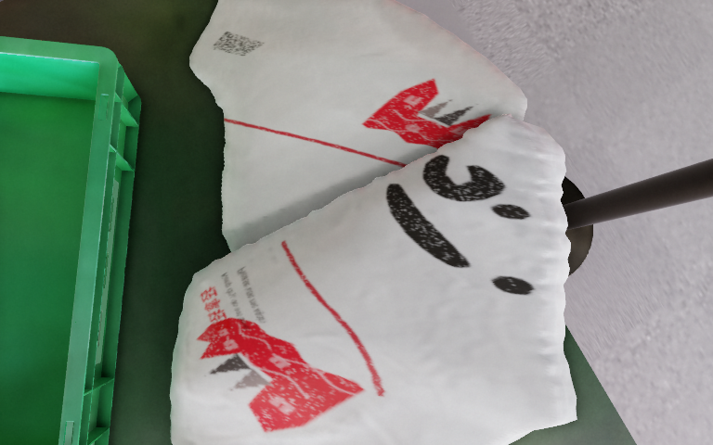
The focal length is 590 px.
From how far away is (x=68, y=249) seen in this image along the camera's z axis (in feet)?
2.025

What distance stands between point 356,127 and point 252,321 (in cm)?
23.8

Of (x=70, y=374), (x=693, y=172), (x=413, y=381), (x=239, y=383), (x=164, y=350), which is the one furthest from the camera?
(x=693, y=172)

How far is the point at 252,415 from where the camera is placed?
0.555 metres

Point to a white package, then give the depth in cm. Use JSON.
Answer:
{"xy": [304, 325], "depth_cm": 56.2}

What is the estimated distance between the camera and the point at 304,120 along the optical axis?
25.06 inches

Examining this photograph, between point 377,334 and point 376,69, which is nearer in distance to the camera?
point 377,334

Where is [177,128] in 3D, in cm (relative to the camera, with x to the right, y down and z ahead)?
(-19.9, -10.5, 65.8)

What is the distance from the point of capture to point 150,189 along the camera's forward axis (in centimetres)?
64.4

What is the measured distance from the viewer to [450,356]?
1.961 ft

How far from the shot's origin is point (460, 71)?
2.272ft

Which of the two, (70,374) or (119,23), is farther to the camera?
(119,23)

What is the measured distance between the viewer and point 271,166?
631 mm

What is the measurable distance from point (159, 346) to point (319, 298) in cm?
19.1

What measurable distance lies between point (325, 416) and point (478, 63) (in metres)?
0.438

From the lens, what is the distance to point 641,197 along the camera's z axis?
3.659ft

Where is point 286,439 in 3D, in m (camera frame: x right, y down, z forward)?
(-0.067, 0.208, 0.565)

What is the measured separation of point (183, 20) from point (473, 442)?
56.3 cm
